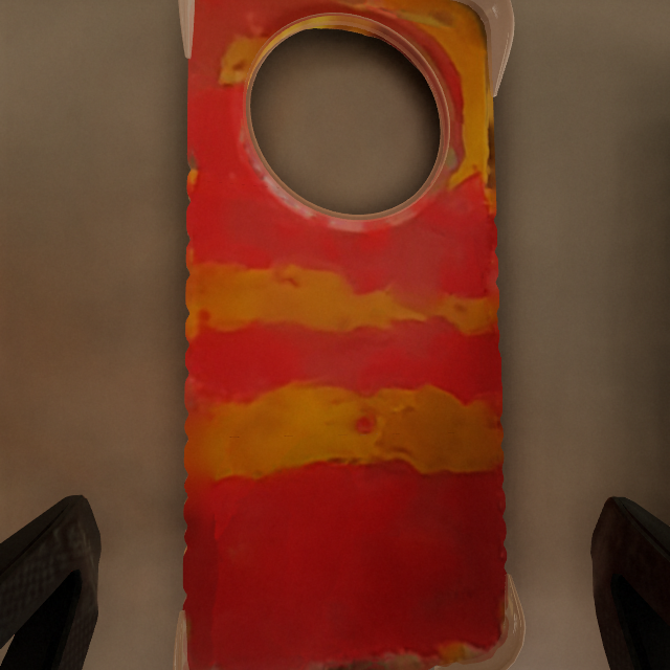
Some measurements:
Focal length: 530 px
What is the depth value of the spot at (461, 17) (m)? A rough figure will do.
The depth of the spot at (461, 17) is 0.13 m.
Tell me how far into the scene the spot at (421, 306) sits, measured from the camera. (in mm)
Seen from the camera, the spot at (421, 306) lies at a depth of 125 mm.
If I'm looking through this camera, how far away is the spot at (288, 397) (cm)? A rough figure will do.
Looking through the camera, the spot at (288, 397) is about 12 cm away.
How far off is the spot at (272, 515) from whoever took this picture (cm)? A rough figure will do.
The estimated depth of the spot at (272, 515) from the camera is 11 cm.
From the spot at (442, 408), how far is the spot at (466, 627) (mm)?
In the real scene, the spot at (442, 408) and the spot at (466, 627) are separated by 51 mm, point to point.
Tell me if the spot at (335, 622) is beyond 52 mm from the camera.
yes
